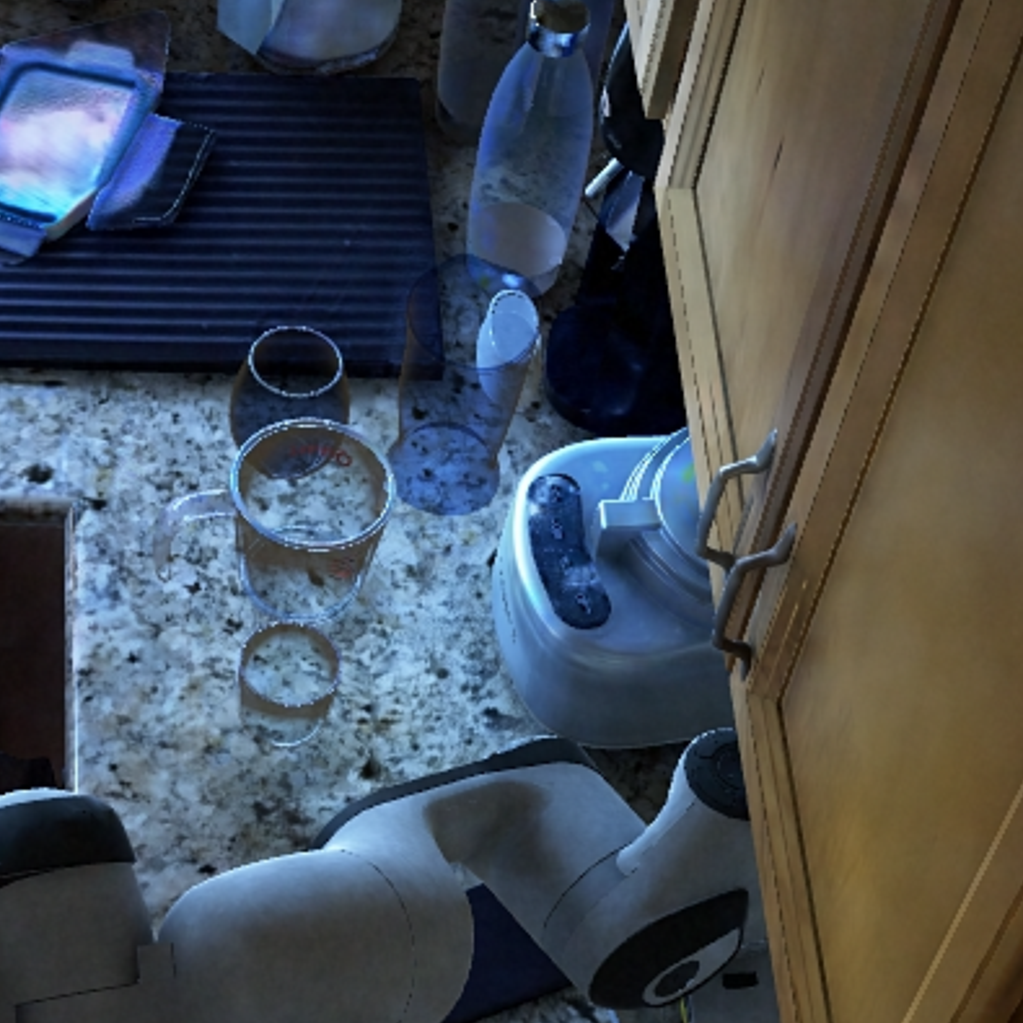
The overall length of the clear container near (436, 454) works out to 0.2 metres.
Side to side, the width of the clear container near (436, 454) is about 0.1 metres.
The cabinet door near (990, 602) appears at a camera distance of 1.2 metres.
